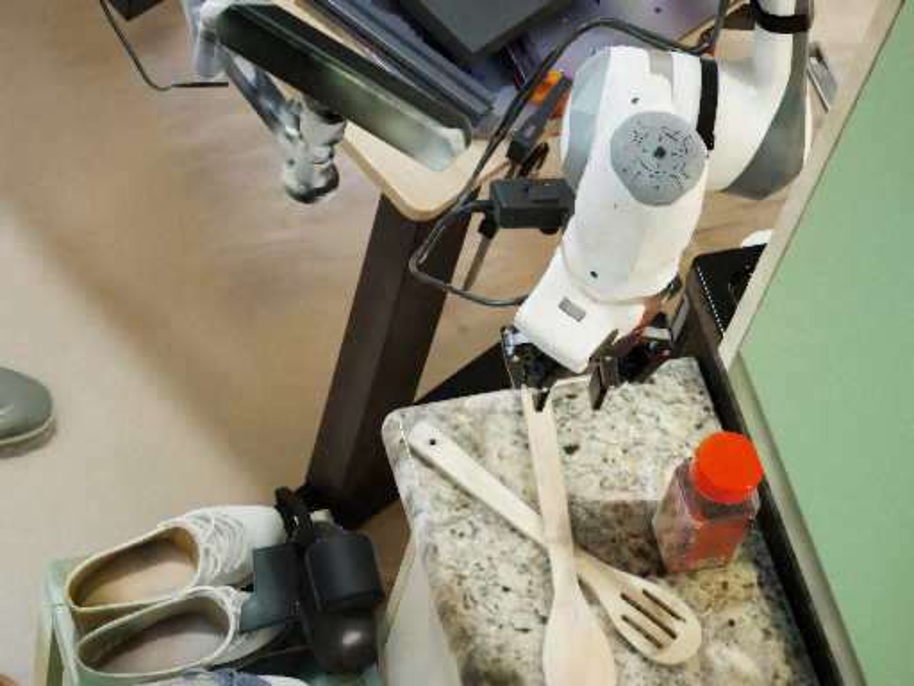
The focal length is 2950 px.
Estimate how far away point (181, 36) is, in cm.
368.5
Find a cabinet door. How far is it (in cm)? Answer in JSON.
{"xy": [841, 104], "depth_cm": 161.9}
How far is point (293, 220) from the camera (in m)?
3.573
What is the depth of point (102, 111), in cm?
360.8
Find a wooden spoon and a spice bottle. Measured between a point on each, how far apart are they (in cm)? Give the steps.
Wooden spoon: at (584, 651), depth ≈ 237.3 cm
Spice bottle: at (684, 510), depth ≈ 236.2 cm
Gap across the image ≈ 13.9 cm
Depth gap = 237.3 − 236.2 = 1.1 cm
Total distance = √(gap across the image² + depth gap²) = √(13.9² + 1.1²) = 13.9 cm
